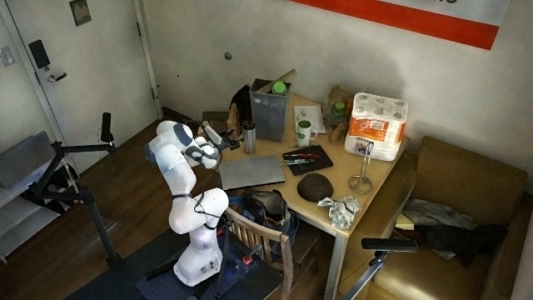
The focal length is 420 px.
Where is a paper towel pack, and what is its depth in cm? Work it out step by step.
Pixel: (366, 111)
Edges: (349, 121), (402, 132)
Span in the image = √((402 − 349)² + (132 − 121)²) = 54 px
True span ≈ 29.8 cm
Distance = focal length × true span / span in the image = 420 × 29.8 / 54 = 231.8 cm
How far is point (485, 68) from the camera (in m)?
2.127
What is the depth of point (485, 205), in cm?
234.8
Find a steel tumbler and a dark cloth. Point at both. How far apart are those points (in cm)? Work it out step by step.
Steel tumbler: pixel (251, 136), depth ≈ 240.2 cm
Dark cloth: pixel (459, 243), depth ≈ 228.0 cm
Gap in the image plane ≈ 128.9 cm
Depth gap = 240.2 − 228.0 = 12.2 cm
Straight-line distance = √(gap in the image plane² + depth gap²) = √(128.9² + 12.2²) = 129.5 cm
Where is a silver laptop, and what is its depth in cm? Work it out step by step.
Pixel: (256, 177)
Edges: (220, 177), (281, 168)
Span in the image = √((281 − 220)² + (177 − 168)²) = 62 px
True span ≈ 34.7 cm
Distance = focal length × true span / span in the image = 420 × 34.7 / 62 = 235.1 cm
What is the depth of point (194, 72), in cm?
345.8
